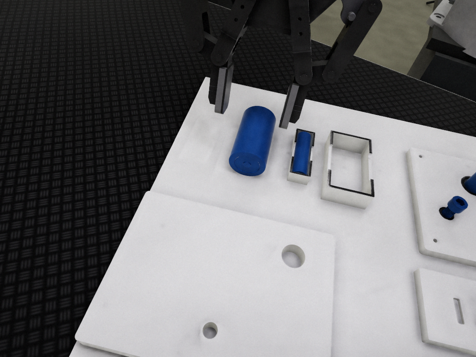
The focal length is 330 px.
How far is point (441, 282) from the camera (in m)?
0.242
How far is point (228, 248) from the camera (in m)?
0.235
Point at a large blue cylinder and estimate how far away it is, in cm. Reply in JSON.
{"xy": [257, 120], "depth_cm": 29.3}
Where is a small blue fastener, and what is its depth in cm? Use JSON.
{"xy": [459, 202], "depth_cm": 27.2}
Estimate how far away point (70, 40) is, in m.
0.399
